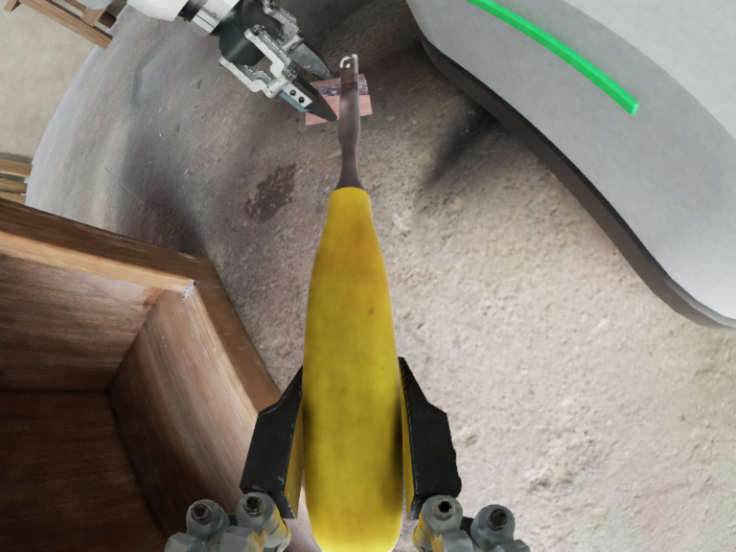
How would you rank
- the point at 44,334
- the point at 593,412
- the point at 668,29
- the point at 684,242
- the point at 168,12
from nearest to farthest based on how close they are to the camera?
the point at 668,29, the point at 684,242, the point at 168,12, the point at 593,412, the point at 44,334

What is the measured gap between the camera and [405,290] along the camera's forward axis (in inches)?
15.47

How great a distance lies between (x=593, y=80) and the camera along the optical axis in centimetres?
14.5

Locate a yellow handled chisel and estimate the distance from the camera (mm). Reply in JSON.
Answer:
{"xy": [370, 471], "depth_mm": 89}

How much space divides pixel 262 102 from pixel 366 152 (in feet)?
0.891

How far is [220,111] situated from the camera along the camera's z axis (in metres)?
0.621

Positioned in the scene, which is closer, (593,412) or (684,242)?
(684,242)

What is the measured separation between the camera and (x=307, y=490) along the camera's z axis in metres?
0.091

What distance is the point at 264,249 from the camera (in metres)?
0.497

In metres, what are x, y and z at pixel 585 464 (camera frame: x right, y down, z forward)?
(0.222, 0.192, 0.276)

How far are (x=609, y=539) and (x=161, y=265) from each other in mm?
645

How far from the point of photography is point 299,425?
3.89 inches

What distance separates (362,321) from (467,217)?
0.976ft

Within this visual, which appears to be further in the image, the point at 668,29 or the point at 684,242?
the point at 684,242

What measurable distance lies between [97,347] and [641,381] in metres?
0.774

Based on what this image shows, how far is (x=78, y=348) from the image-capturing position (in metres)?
0.445

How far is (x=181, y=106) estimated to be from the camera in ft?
2.324

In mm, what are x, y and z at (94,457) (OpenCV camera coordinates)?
(-502, 333, 446)
